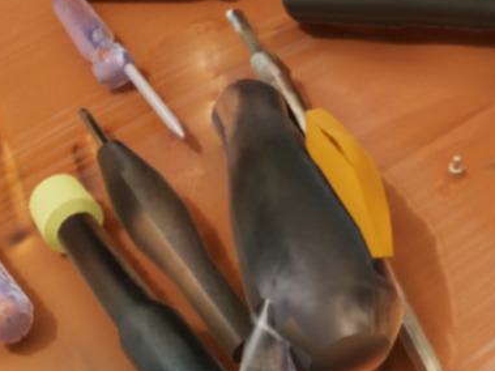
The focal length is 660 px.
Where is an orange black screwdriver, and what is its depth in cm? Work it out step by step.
Position in the image: (308, 190)
Opposite edges: (232, 241), (389, 214)
Size in pixels = √((389 − 232)² + (241 − 214)²) = 159 px
True size ≈ 2.9 cm
Distance from the camera = focal length × true size ÷ size in pixels = 660 × 2.9 ÷ 159 = 12.0 cm
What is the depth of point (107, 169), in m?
0.141
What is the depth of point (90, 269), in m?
0.124
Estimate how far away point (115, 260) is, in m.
0.126
